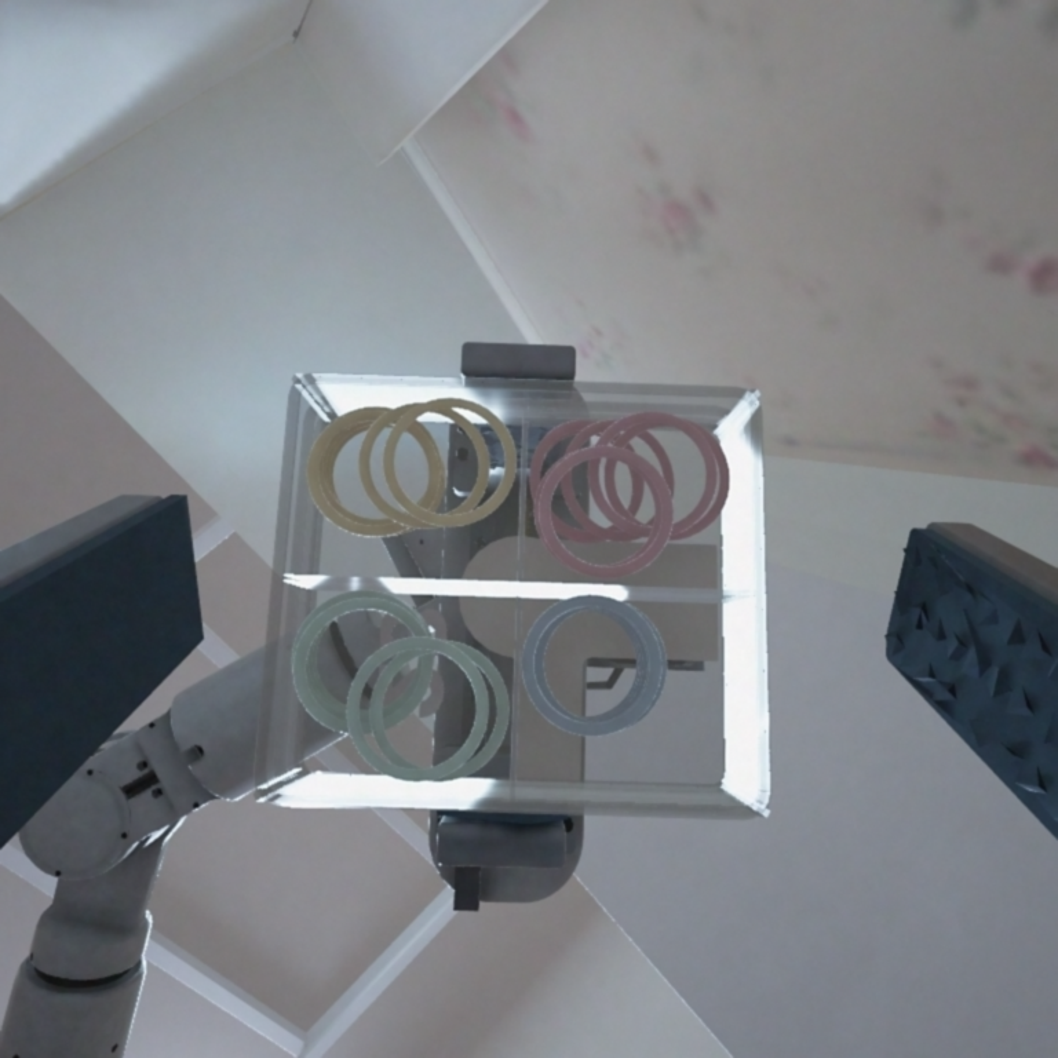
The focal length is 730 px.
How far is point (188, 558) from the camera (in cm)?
9.2
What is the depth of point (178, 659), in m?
0.09
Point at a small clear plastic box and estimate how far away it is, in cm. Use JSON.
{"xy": [424, 648], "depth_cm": 10.4}
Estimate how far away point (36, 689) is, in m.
0.07
